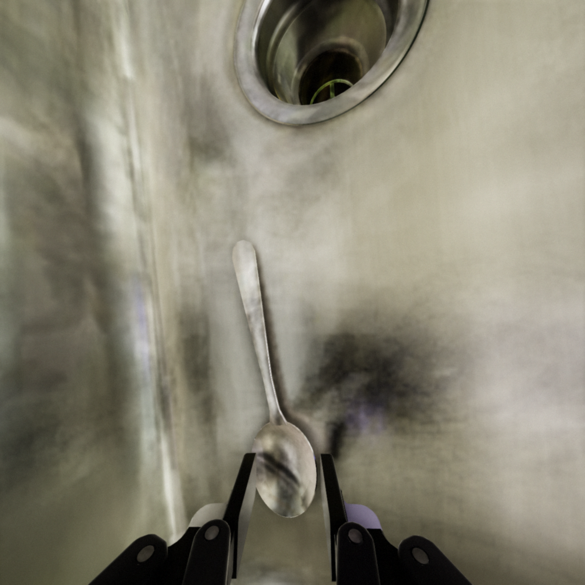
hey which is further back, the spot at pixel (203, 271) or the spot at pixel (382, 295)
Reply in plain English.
It's the spot at pixel (203, 271).
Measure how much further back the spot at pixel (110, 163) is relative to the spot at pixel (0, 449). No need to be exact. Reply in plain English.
The spot at pixel (110, 163) is 4 centimeters farther back.
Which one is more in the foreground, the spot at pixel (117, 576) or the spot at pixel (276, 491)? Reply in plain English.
Closer: the spot at pixel (117, 576)
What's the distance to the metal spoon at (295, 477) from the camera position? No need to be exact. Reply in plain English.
I'd say 12 centimeters.
